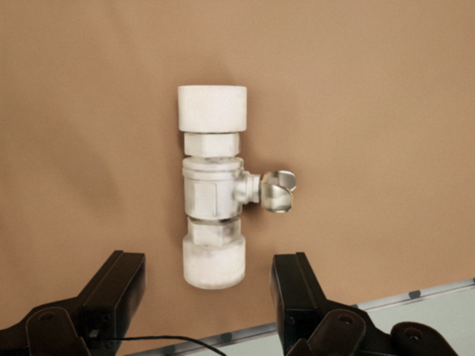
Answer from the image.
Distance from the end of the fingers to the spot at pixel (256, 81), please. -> Approximately 0.098 m.
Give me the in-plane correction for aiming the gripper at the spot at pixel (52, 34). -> Approximately 0.083 m left and 0.115 m up.
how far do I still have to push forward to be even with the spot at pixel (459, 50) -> Approximately 0.029 m.
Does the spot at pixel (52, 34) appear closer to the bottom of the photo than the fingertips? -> No.
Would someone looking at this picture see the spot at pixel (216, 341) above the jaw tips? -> No.
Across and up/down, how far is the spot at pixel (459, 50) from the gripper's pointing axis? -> You'd move 0.130 m right and 0.106 m up.
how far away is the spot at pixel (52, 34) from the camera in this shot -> It's roughly 0.180 m from the lens.
